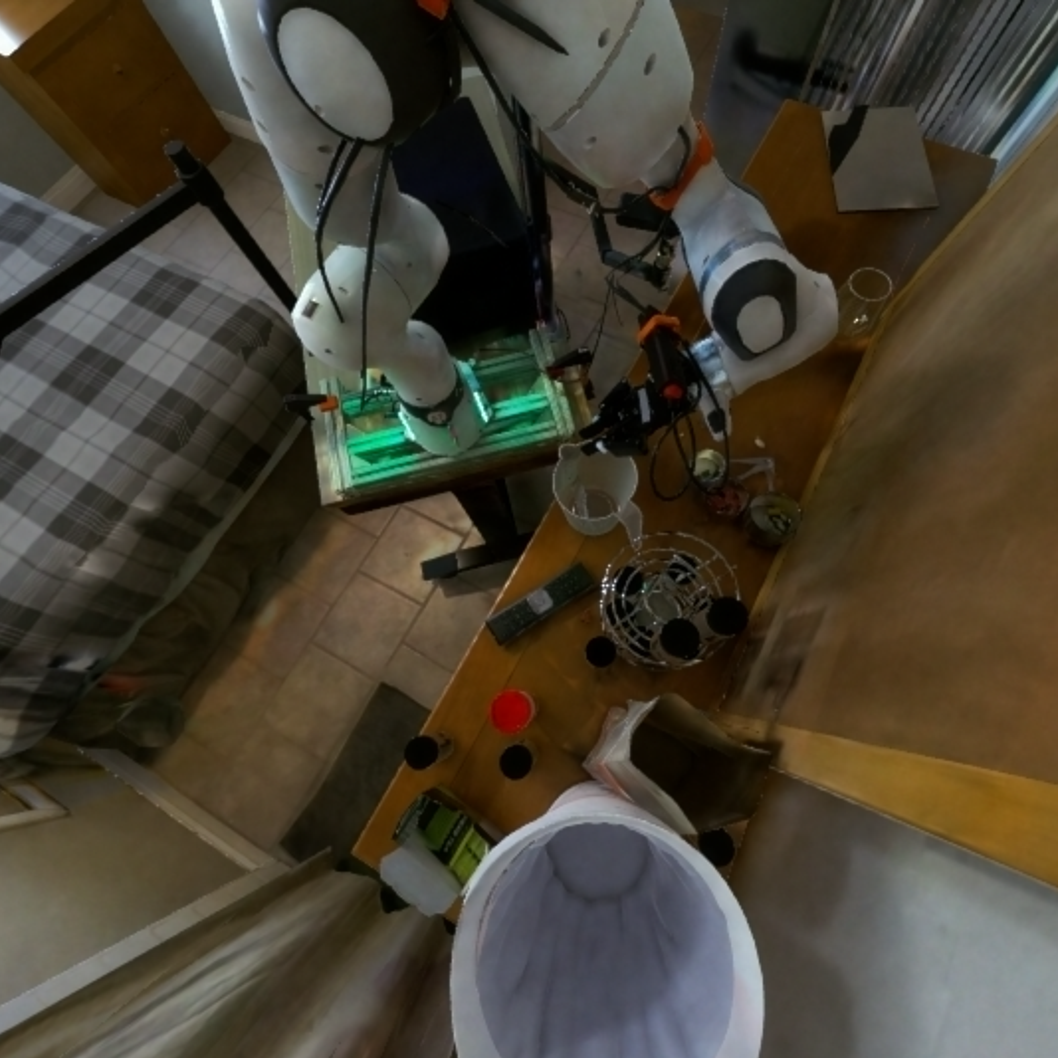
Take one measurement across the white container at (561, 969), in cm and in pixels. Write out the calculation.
Actual size: about 23.9 cm
Edge pixels: (452, 969), (760, 969)
Apparent size = 760 - 452 = 308 px
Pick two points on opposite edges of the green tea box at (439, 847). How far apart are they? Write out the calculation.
Actual size: about 15.7 cm
Edge pixels: (402, 898), (471, 806)
Apparent size = sqrt((471 - 402)^2 + (898 - 806)^2) = 115 px
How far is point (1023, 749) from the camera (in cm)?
23.1
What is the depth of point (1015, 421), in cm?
36.2
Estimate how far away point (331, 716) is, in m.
1.579
